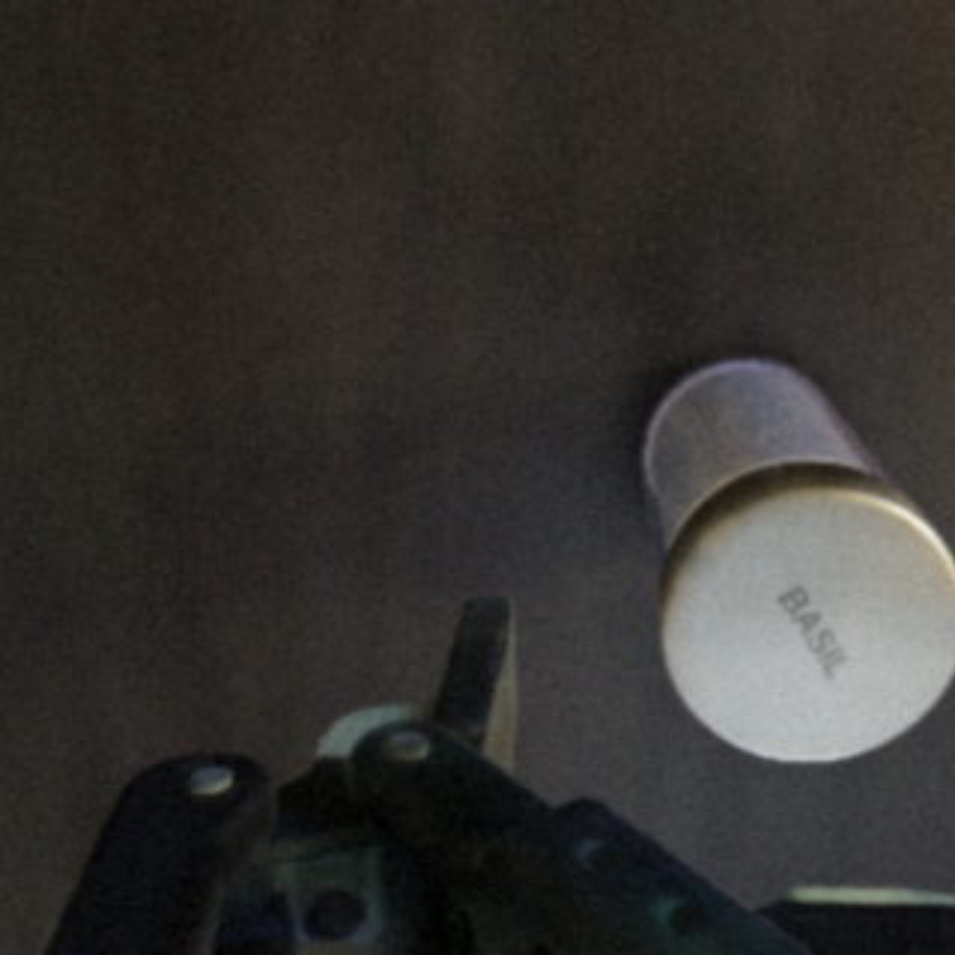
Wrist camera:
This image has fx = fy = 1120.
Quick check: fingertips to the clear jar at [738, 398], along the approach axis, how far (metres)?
0.047

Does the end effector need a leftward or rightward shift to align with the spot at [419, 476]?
left

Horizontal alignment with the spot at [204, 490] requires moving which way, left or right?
left

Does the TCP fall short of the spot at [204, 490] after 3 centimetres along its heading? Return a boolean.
True

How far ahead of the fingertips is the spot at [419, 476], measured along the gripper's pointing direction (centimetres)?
8.5

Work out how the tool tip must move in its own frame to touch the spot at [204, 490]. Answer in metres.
left by 0.121; down by 0.010; forward by 0.085

